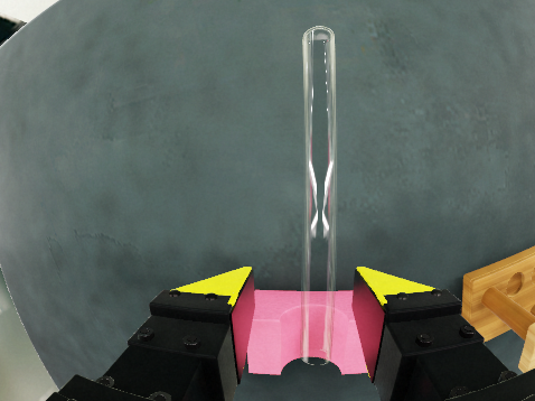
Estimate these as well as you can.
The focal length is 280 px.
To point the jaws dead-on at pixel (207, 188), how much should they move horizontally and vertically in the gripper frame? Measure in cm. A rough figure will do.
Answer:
left 6cm, then up 4cm
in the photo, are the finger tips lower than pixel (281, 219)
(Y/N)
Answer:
Y
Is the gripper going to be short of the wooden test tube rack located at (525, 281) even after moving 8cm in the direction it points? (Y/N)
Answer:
N
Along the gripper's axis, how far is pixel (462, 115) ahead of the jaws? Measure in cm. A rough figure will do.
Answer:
about 7cm
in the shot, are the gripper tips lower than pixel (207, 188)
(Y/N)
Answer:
Y
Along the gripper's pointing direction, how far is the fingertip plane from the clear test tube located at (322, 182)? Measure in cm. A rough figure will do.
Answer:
about 4cm
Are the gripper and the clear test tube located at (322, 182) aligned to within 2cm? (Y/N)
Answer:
N
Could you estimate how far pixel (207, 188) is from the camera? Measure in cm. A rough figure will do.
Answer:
about 17cm
